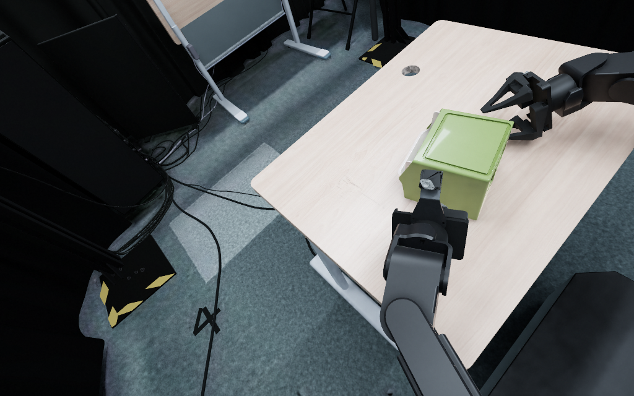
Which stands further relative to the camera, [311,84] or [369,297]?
[311,84]

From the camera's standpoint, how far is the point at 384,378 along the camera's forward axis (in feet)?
3.23

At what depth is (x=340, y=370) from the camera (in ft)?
3.38

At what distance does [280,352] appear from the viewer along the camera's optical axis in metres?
1.11

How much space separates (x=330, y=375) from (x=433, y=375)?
85.6cm

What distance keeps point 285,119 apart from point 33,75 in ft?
3.77

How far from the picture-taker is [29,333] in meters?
1.07

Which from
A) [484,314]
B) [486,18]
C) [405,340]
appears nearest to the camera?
[405,340]

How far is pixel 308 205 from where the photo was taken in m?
0.69

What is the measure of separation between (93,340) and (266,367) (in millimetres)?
795

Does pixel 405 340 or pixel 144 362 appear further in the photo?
pixel 144 362

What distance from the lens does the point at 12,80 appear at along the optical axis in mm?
1150

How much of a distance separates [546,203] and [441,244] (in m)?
0.32

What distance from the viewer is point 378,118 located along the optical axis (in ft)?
2.57

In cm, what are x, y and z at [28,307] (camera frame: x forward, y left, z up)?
(125.0, 120.0, -45.6)

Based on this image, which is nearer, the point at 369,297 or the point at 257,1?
the point at 369,297

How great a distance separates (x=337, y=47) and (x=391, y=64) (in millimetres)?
1459

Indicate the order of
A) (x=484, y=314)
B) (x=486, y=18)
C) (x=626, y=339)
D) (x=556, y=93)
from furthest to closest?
(x=486, y=18) > (x=626, y=339) > (x=556, y=93) > (x=484, y=314)

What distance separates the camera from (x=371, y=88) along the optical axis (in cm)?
85.9

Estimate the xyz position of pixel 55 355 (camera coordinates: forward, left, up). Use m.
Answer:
(1.131, 0.984, -0.592)

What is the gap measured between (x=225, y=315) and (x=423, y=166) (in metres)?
1.08

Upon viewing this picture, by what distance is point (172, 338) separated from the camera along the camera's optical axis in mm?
1260

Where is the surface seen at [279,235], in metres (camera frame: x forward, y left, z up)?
(1.405, 0.175, -0.175)
